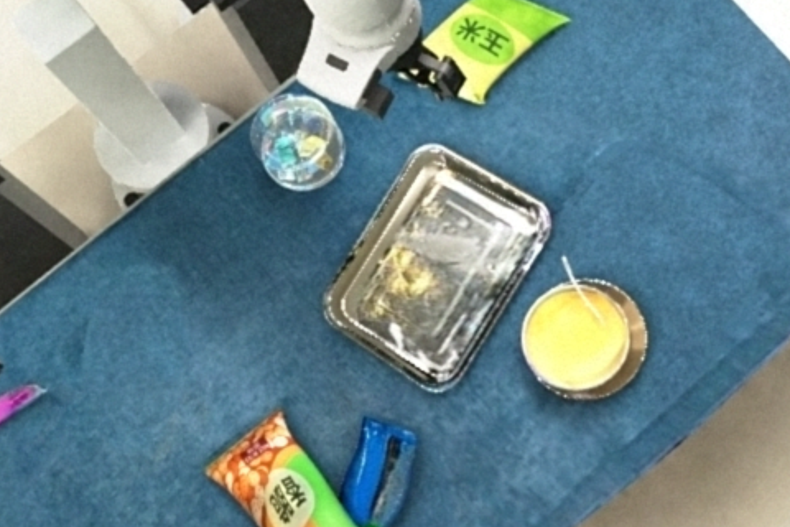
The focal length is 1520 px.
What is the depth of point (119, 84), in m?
2.005
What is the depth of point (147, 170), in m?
2.225
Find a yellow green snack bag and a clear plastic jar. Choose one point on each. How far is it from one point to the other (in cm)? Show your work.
Yellow green snack bag: pixel (471, 30), depth ≈ 184.7 cm
Clear plastic jar: pixel (302, 153), depth ≈ 177.0 cm
Offset across the image ≈ 24.6 cm
Depth offset = 184.7 - 177.0 = 7.7 cm
Straight-line distance = sqrt(offset across the image^2 + depth offset^2) = sqrt(24.6^2 + 7.7^2) = 25.8 cm
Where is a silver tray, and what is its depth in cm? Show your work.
Pixel: (453, 252)
Opposite edges: (379, 357), (493, 173)
Apparent span = sqrt((493 - 379)^2 + (357 - 173)^2) = 216 px
True span ≈ 25.6 cm
Depth = focal length * true span / apparent span = 1520 * 25.6 / 216 = 180.1 cm
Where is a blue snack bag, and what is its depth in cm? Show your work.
Pixel: (387, 466)
Opposite edges: (345, 471), (409, 492)
Apparent span = sqrt((409 - 345)^2 + (492 - 471)^2) = 67 px
True span ≈ 7.9 cm
Depth = focal length * true span / apparent span = 1520 * 7.9 / 67 = 179.2 cm
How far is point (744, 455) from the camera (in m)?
2.447
